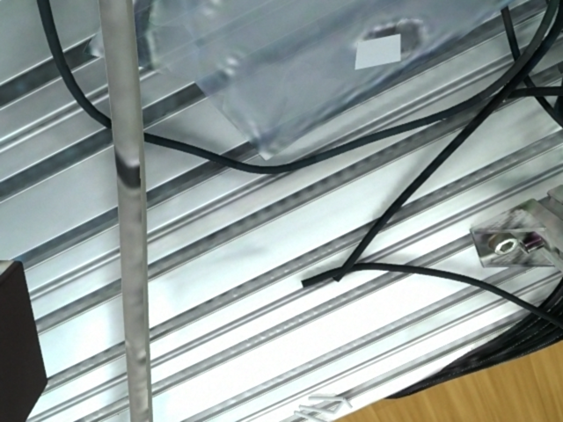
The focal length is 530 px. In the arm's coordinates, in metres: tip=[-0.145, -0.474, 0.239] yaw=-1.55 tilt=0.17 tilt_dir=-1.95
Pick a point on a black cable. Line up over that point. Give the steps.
Black cable: pixel (421, 123)
Where the gripper would land: (234, 51)
Error right in the picture ~ 0.095 m
Error up in the picture ~ -0.040 m
Picture right, in the arm's axes = (cos(yaw), sin(yaw)) = (cos(-1.55), sin(-1.55)) = (0.021, -1.000)
Picture up, in the arm's axes = (-sin(yaw), cos(yaw)) = (1.000, 0.021)
Move = error right * picture right + error up * picture up = 0.095 * (0.021, -1.000) + (-0.040) * (1.000, 0.021) = (-0.038, -0.096) m
New position = tip + move = (-0.145, -0.474) + (-0.038, -0.096) = (-0.183, -0.570) m
Length of the move = sqrt((-0.038)**2 + (-0.096)**2) = 0.103 m
Lined up already (within 0.02 m)? 0.103 >= 0.02, so no
